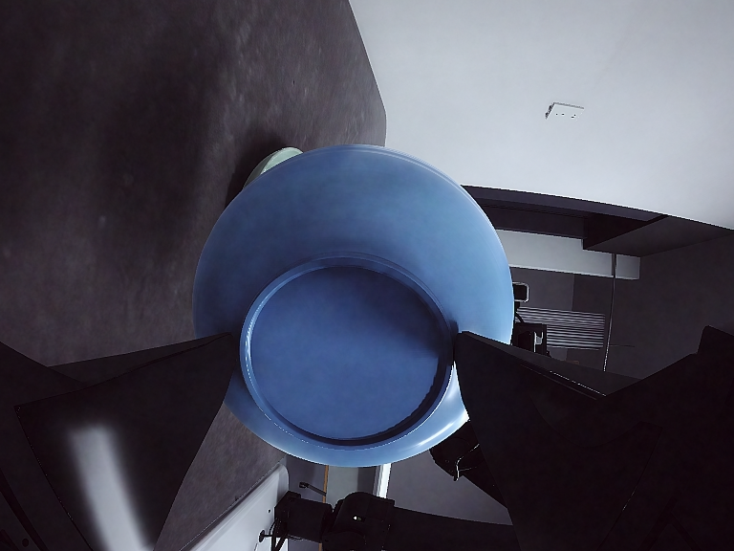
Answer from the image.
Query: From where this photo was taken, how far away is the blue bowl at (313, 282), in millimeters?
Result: 94
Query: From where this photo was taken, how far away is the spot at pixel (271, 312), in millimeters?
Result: 95
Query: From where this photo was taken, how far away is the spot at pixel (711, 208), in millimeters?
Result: 1054
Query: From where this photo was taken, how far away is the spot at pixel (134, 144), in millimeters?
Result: 177
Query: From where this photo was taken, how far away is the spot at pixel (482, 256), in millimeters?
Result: 103
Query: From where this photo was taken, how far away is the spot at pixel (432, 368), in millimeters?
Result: 99
